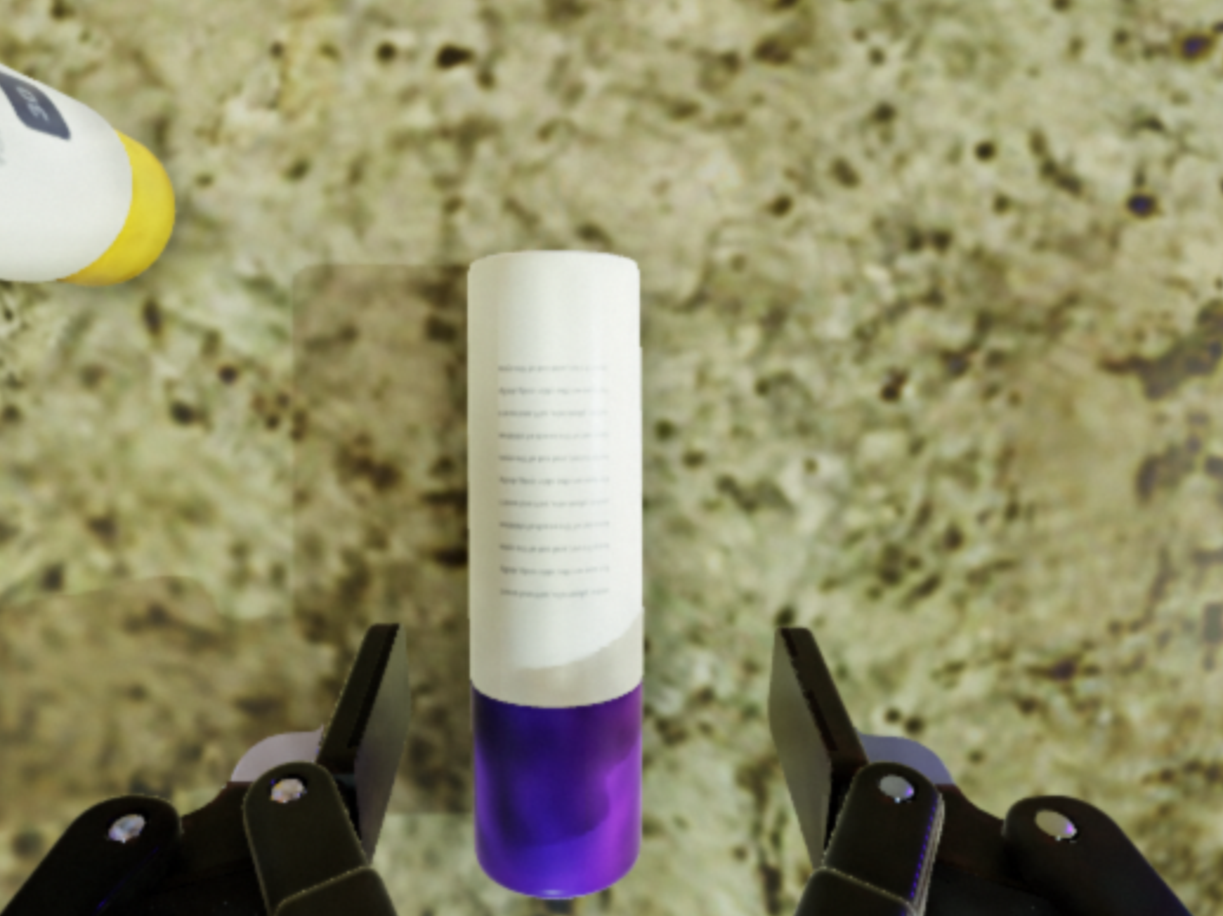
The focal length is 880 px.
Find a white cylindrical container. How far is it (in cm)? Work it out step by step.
Position in the image: (532, 605)
Edges: (554, 250), (554, 708)
Size in the image = 708 - 250 = 458 px
Physical size ≈ 8.4 cm
Depth = focal length · physical size / size in the image = 880 · 8.4 / 458 = 16.1 cm
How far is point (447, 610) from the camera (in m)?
0.195
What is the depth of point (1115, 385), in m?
0.197
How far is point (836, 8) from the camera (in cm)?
19.8
